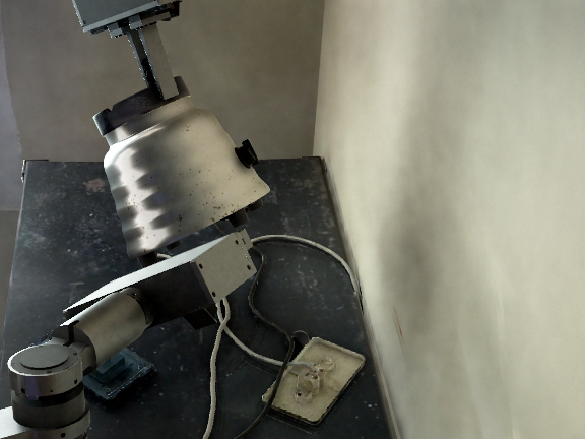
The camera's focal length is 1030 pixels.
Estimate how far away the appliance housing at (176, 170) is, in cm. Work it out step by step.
Real size ≈ 16.7 cm
Opposite edges: (139, 91), (203, 228)
Size in pixels = sqrt((203 - 139)^2 + (228 - 91)^2) = 151 px
Distance = focal length * real size / size in pixels = 1030 * 16.7 / 151 = 113.9 cm
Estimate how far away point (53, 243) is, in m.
1.335
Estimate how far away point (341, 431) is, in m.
1.118
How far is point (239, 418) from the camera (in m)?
1.128
